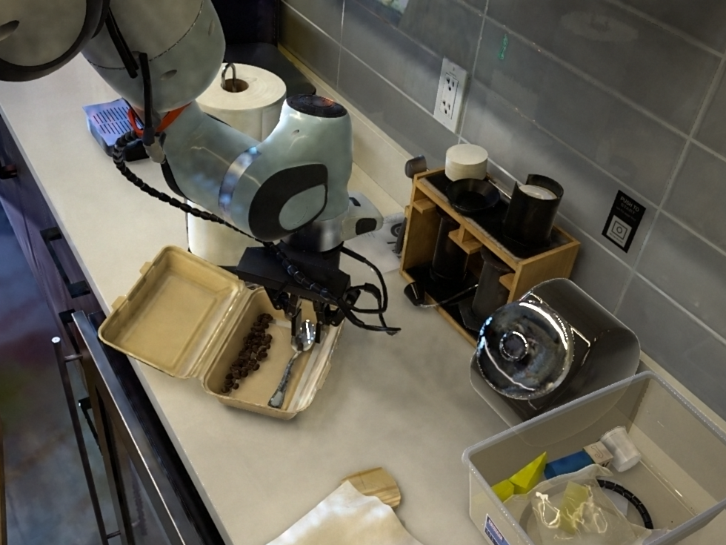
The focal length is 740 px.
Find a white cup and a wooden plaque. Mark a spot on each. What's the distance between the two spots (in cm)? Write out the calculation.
White cup: at (613, 439), depth ≈ 100.3 cm
Wooden plaque: at (379, 489), depth ≈ 94.8 cm
Difference in the image plane ≈ 31.9 cm
Depth difference = 100.3 − 94.8 = 5.5 cm
Straight-line distance = √(difference in the image plane² + depth difference²) = √(31.9² + 5.5²) = 32.4 cm
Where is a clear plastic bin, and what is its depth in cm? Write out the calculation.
Position in the image: (700, 468)
Edge pixels: (489, 544), (705, 417)
Size in pixels = √((705 − 489)² + (544 − 417)²) = 251 px
True size ≈ 32.9 cm
Depth = focal length × true size / size in pixels = 740 × 32.9 / 251 = 97.0 cm
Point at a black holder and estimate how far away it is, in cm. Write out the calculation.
Position in the image: (524, 232)
Edge pixels: (521, 249), (540, 175)
Size in pixels = √((540 − 521)² + (249 − 175)²) = 76 px
True size ≈ 10.9 cm
Depth = focal length × true size / size in pixels = 740 × 10.9 / 76 = 106.1 cm
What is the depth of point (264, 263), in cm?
87.6
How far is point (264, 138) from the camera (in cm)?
106.2
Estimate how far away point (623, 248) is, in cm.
103.3
